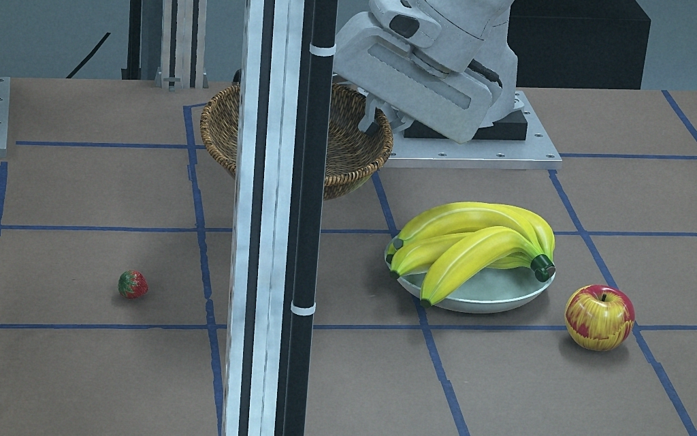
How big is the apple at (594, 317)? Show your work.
Actual size ≈ 7.7 cm
Endpoints: (564, 317), (635, 317)
Size in pixels = 635 - 564 = 71 px
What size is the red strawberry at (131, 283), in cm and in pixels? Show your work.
Actual size ≈ 3.3 cm
Endpoints: (126, 271), (137, 298)
Size in pixels = √((137 - 126)² + (298 - 271)²) = 29 px
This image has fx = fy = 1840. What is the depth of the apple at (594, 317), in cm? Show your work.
Depth = focal length × actual size / size in pixels = 1840 × 7.7 / 71 = 199.5 cm
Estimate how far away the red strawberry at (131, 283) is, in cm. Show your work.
Depth = focal length × actual size / size in pixels = 1840 × 3.3 / 29 = 209.4 cm
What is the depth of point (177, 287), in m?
2.115
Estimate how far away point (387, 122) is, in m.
2.099
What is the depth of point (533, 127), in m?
2.587
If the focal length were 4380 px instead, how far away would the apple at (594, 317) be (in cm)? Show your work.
Depth = focal length × actual size / size in pixels = 4380 × 7.7 / 71 = 475.0 cm
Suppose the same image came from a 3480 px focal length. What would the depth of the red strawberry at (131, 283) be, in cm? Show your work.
Depth = focal length × actual size / size in pixels = 3480 × 3.3 / 29 = 396.0 cm
